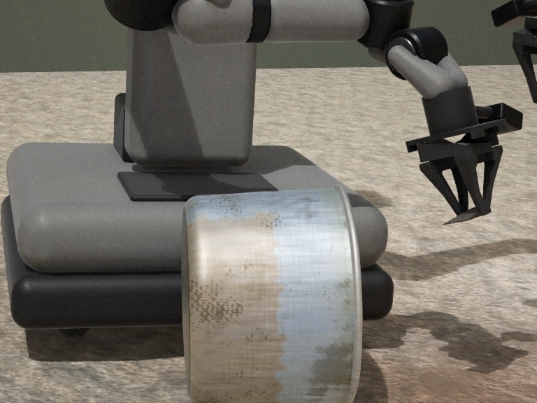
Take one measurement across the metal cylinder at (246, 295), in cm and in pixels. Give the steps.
Physical span ≈ 18.7 cm
Opposite edges: (181, 298), (362, 292)
Apparent span = √((362 − 181)² + (298 − 292)²) = 181 px
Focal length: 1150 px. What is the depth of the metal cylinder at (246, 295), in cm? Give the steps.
Depth = focal length × physical span ÷ apparent span = 1150 × 18.7 ÷ 181 = 118.8 cm
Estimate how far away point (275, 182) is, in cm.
158.5
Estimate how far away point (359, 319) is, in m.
1.180
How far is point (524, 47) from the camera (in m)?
1.380
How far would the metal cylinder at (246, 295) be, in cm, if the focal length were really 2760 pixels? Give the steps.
Depth = focal length × physical span ÷ apparent span = 2760 × 18.7 ÷ 181 = 285.1 cm
